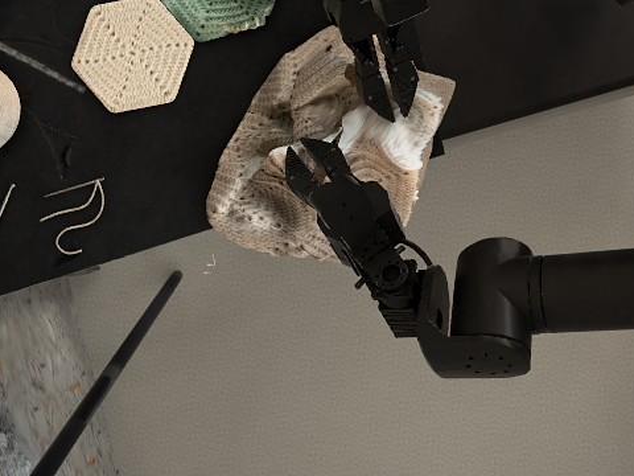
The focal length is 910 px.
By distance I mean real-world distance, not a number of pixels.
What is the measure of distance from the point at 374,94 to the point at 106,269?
1073mm

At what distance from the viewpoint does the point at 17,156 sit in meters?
1.245

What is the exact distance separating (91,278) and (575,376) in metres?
1.074

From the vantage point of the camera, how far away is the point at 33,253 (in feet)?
4.070

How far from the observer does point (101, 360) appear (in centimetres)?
197.0

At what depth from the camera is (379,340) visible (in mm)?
1986

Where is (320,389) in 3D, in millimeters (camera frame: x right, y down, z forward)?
(7, 329, 1979)

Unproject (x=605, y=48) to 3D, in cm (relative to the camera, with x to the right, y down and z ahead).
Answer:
(53.7, -35.3, 170.8)

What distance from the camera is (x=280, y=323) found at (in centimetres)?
198.2

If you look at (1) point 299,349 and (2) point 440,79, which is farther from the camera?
(1) point 299,349

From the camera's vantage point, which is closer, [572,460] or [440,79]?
[440,79]

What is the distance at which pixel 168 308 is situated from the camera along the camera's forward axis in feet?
6.488

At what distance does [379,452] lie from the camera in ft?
6.485

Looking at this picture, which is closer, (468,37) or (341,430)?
(468,37)

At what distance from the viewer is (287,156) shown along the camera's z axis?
42.23 inches

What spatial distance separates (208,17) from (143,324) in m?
0.600

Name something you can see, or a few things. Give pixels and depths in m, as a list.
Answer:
- black pipe (73, 423): 1.197 m
- cream crocheted motif (112, 60): 1.248 m

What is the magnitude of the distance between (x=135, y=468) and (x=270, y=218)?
1013 mm
